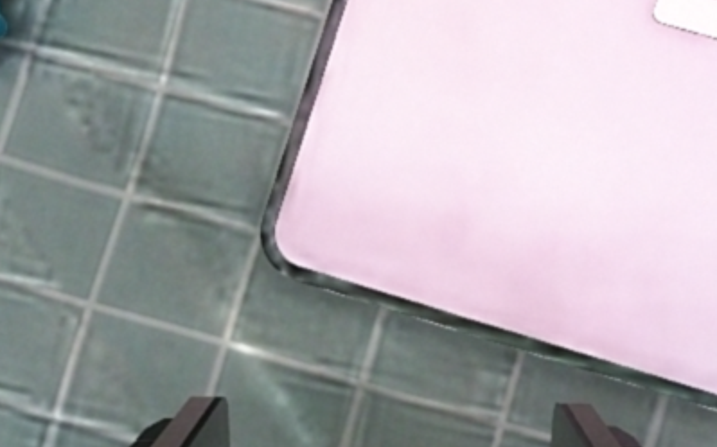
[INFO] direct distance point 597,167–the whiteboard located at 453,54: 6 centimetres
[INFO] depth at point 207,429: 13 centimetres
[INFO] the whiteboard located at 453,54 depth from viewpoint: 24 centimetres
[INFO] line length point 556,6 to point 468,85: 4 centimetres
